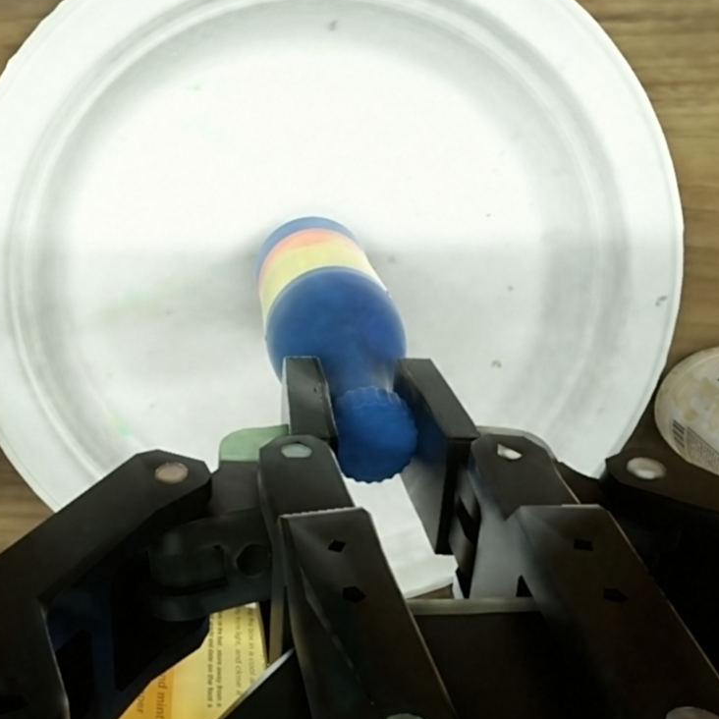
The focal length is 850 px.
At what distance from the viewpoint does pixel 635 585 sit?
96mm

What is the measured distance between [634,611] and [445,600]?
0.82 inches

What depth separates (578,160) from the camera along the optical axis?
25.4 centimetres

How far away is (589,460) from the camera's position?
0.285 meters

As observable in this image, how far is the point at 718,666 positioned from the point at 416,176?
169 mm

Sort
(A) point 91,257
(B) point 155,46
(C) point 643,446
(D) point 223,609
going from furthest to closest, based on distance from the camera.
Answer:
(C) point 643,446 > (A) point 91,257 > (B) point 155,46 > (D) point 223,609

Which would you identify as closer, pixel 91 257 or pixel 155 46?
pixel 155 46

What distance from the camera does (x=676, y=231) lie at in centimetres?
26.0

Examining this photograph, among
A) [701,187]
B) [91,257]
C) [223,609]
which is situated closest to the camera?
[223,609]

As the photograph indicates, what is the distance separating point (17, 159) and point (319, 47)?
0.092 metres

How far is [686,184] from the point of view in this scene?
0.278m

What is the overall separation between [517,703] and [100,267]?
202 mm

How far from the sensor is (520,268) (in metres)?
0.278

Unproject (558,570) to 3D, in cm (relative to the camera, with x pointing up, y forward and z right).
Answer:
(-2.3, 9.7, 2.1)

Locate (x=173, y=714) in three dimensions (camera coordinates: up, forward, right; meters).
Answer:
(-0.102, 0.246, -0.054)

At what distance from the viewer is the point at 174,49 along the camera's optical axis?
23.0cm

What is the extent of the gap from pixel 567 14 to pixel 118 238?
0.143m

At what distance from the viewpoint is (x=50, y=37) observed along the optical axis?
0.686 ft

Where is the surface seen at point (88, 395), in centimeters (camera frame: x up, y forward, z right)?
(-1.2, 26.8, -8.8)

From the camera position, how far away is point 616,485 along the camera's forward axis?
4.99 inches

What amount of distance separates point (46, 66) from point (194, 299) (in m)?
0.084
